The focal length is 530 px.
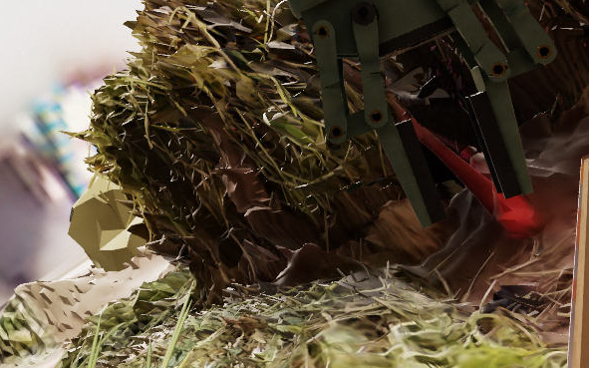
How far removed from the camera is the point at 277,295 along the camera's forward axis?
956 mm

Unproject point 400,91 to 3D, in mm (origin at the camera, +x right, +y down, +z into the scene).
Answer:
(221, -194, 1118)

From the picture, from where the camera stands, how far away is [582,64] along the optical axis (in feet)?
3.991

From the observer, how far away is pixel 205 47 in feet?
3.180

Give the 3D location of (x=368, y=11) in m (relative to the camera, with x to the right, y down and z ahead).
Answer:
(0.032, -0.075, 0.233)

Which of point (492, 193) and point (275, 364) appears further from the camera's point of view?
point (492, 193)

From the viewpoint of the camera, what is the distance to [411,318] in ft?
2.368

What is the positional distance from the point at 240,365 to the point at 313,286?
7.69 inches

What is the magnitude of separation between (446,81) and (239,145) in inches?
18.80

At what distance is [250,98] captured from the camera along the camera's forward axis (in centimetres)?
96.3

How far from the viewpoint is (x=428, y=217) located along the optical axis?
0.813 ft

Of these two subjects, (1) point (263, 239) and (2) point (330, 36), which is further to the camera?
(1) point (263, 239)

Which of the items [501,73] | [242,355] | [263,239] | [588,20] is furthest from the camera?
[263,239]

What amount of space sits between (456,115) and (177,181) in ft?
2.311

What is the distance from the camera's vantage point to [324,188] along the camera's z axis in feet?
3.287

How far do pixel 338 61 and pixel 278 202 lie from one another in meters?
0.777

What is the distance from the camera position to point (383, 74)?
44.14 inches
